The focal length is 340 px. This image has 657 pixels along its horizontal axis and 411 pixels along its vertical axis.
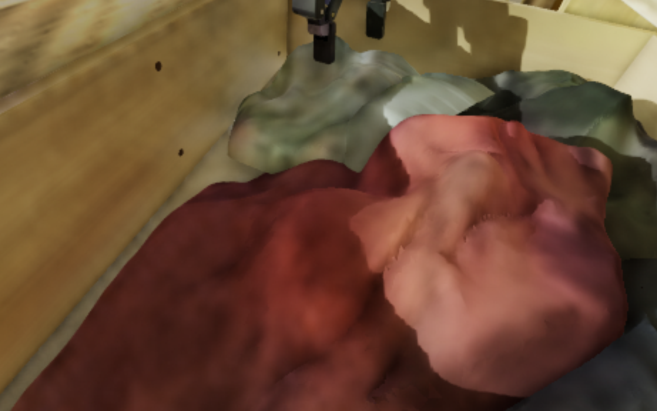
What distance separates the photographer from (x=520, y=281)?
162mm

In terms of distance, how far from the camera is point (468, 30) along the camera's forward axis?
41.5 cm

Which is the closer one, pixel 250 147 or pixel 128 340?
pixel 128 340

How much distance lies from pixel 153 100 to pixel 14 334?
16.4 centimetres

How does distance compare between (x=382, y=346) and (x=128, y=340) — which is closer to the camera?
(x=382, y=346)

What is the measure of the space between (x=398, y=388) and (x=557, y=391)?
0.257 ft

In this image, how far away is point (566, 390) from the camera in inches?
6.38

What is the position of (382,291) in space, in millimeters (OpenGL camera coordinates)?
(27, -40, -166)

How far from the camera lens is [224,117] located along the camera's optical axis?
14.56 inches

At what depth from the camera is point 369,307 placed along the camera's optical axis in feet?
0.55

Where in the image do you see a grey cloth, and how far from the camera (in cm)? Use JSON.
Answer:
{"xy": [287, 124], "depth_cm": 32.4}

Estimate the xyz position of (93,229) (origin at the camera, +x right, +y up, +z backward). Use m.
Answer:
(-0.157, -0.014, -0.236)

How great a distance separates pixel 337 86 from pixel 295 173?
3.91 inches

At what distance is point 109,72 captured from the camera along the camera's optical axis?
0.681ft

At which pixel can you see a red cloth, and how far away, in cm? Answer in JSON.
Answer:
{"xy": [357, 400], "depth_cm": 15.3}

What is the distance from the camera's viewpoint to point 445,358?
155mm

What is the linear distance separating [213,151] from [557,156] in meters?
0.31

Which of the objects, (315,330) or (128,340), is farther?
(128,340)

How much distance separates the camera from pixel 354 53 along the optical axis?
36.9 cm
